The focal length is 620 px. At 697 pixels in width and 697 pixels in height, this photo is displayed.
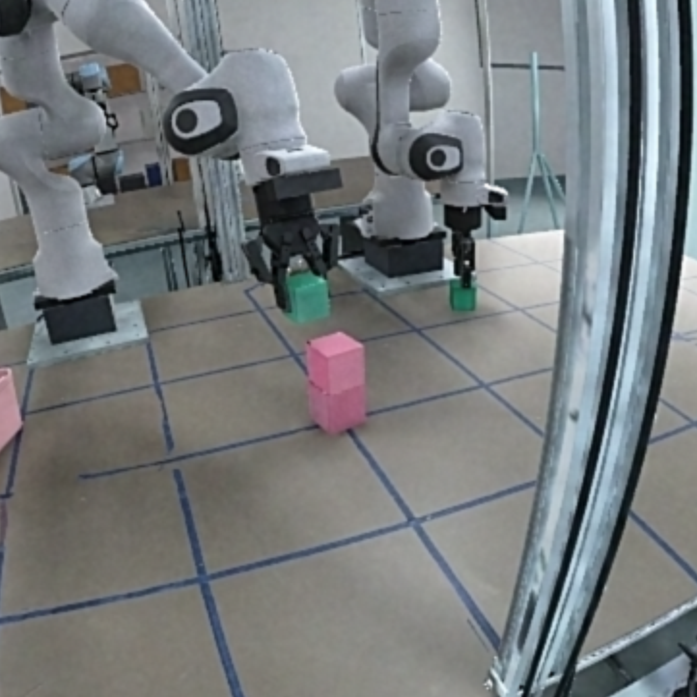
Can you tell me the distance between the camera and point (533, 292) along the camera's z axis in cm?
133.3

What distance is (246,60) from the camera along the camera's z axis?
710 millimetres

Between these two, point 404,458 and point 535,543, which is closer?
point 535,543

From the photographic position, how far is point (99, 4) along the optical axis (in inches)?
27.65

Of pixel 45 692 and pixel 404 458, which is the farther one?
pixel 404 458

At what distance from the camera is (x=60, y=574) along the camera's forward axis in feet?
1.98

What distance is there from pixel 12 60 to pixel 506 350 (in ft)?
3.27

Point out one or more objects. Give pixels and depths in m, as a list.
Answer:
- pink cube (334, 352): 0.814 m

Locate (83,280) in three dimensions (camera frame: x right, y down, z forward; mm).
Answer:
(-519, -142, 1150)

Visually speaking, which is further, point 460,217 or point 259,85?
point 460,217

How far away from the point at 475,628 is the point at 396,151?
2.712 ft

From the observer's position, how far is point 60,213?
3.568 feet

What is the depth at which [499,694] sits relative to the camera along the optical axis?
0.47 meters

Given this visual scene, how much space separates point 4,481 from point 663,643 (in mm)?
1452

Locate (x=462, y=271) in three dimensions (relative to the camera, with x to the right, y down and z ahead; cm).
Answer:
(21.8, -14.7, 116.8)

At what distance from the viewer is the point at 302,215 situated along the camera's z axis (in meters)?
0.80

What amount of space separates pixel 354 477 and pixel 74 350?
67.7cm

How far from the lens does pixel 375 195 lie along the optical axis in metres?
1.38
